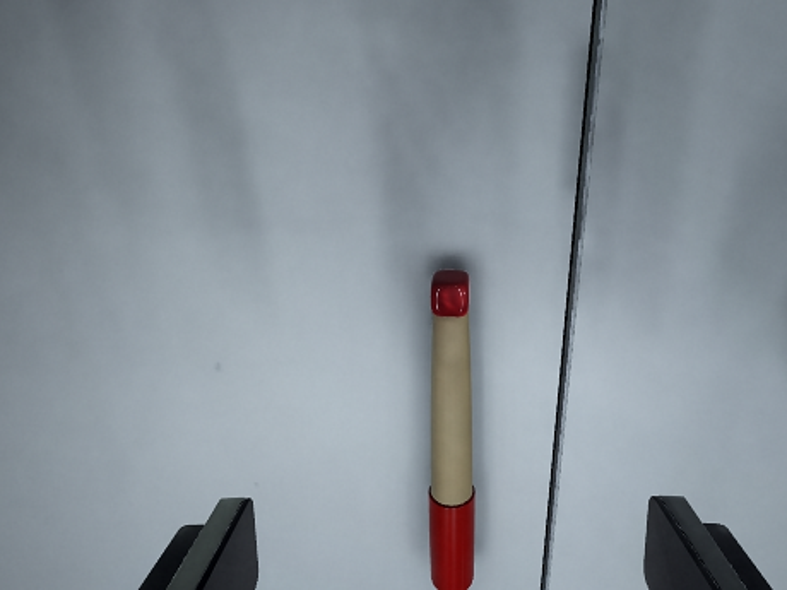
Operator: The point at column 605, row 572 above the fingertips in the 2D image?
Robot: No
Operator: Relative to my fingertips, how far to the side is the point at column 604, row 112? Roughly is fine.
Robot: Right by 4 centimetres
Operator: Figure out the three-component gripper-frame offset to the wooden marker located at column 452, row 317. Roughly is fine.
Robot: Right by 0 centimetres / up by 3 centimetres / forward by 5 centimetres
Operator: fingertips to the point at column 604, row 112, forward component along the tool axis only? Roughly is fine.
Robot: 4 centimetres
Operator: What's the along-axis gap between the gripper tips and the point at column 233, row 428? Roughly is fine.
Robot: 8 centimetres
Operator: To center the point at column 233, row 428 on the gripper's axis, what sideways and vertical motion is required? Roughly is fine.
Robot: Left by 8 centimetres / down by 2 centimetres
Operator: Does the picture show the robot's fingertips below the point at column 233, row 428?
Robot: Yes
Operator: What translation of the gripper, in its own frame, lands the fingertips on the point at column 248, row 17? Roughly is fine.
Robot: Left by 5 centimetres / up by 11 centimetres / forward by 4 centimetres
